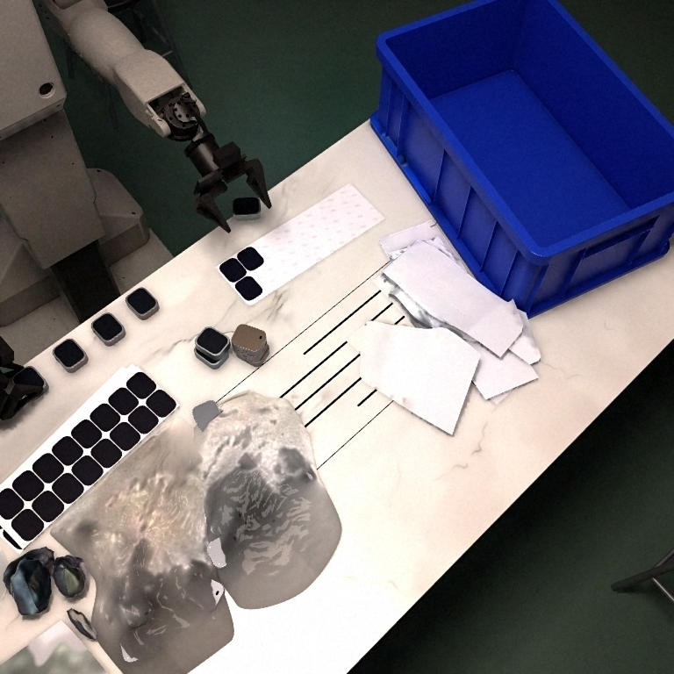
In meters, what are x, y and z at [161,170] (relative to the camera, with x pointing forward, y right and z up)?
(2.673, -0.580, 0.551)

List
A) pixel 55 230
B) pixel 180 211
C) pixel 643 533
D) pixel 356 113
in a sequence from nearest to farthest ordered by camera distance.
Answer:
pixel 55 230
pixel 643 533
pixel 180 211
pixel 356 113

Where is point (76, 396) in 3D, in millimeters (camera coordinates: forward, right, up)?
(1479, -477, -109)

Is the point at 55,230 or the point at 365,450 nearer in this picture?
the point at 365,450

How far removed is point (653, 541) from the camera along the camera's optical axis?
2115mm

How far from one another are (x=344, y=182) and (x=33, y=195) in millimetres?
631

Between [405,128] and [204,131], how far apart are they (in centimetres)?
45.1

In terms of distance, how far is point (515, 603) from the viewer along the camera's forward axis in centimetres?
203.5

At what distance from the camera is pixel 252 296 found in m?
1.583

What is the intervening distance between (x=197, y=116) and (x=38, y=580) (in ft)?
2.699

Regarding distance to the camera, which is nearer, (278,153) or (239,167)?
(239,167)

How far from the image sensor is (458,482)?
4.640ft

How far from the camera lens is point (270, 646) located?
1281mm

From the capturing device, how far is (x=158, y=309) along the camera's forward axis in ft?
5.123

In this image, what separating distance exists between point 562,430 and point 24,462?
0.959 metres

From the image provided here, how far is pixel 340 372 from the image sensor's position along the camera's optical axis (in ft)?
4.959

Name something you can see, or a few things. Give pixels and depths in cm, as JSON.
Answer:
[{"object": "black pad sheet", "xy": [111, 441], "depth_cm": 143.1}, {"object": "white paper sheet", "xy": [448, 362], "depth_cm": 148.1}, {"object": "blue plastic crate", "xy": [592, 178], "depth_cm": 173.4}, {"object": "translucent plastic bag", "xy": [297, 523], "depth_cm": 134.7}]

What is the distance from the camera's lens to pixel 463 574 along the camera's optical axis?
2.067 metres
